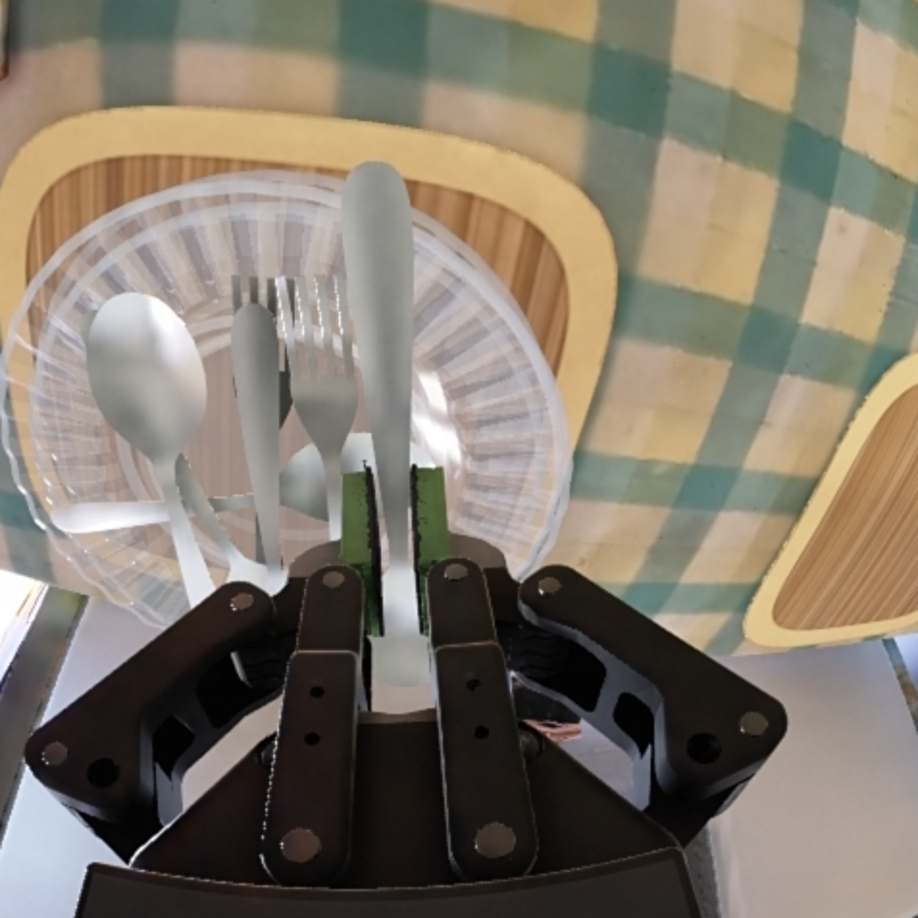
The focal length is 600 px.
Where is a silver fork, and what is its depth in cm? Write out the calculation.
Location: (312, 393)
Opposite edges: (296, 410), (357, 401)
Size in the image = sqrt((357 - 296)**2 + (410 - 401)**2) = 62 px
Physical size ~ 2.0 cm
Distance from the camera = focal length * physical size / size in the image = 600 * 2.0 / 62 = 19.4 cm
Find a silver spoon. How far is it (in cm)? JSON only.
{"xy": [147, 387], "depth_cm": 18.2}
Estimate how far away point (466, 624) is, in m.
0.102
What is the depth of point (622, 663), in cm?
9.1
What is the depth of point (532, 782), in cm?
7.4
